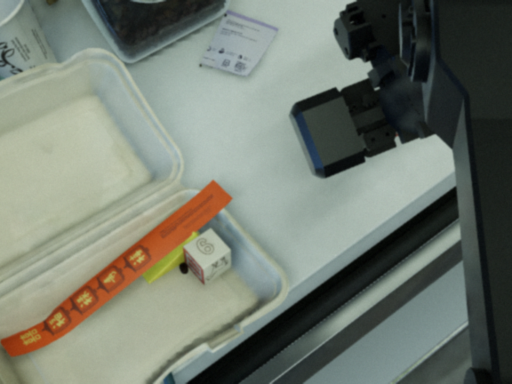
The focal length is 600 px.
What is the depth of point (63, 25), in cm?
71.4
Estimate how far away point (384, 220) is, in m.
0.54
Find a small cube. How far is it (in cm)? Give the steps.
Location: (197, 254)
Endpoints: (195, 238), (220, 273)
Apparent size = √((220 − 195)² + (273 − 238)²) = 43 px
Physical size ≈ 3.9 cm
Distance = focal length × physical size / apparent size = 600 × 3.9 / 43 = 54.4 cm
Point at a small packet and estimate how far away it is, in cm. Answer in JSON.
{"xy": [227, 51], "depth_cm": 65.6}
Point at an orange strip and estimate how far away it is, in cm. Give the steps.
Location: (150, 248)
Endpoints: (9, 355), (225, 192)
Apparent size = √((225 − 9)² + (355 − 192)²) = 271 px
Physical size ≈ 22.0 cm
Distance = focal length × physical size / apparent size = 600 × 22.0 / 271 = 48.7 cm
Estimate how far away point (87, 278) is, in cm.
51.1
